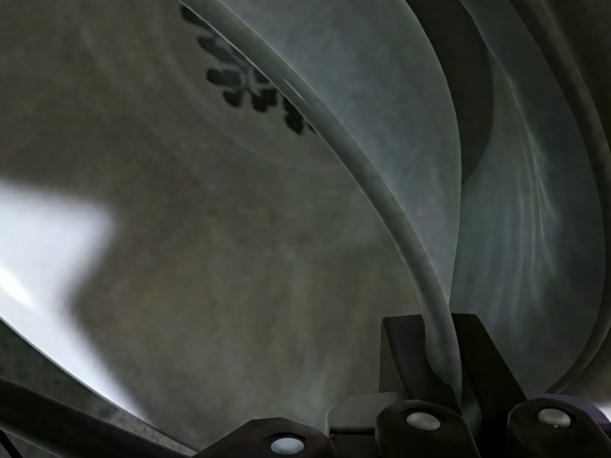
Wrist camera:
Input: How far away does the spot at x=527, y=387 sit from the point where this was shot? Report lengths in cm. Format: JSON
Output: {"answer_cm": 19.4}
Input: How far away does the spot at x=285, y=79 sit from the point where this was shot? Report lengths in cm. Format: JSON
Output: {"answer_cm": 11.4}
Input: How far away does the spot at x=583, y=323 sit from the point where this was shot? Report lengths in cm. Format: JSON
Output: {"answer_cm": 16.9}
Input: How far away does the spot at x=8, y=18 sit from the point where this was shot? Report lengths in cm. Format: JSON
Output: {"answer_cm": 20.9}
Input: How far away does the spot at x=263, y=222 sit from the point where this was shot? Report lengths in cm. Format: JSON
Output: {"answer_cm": 23.7}
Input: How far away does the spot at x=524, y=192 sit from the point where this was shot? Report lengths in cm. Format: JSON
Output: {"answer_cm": 18.5}
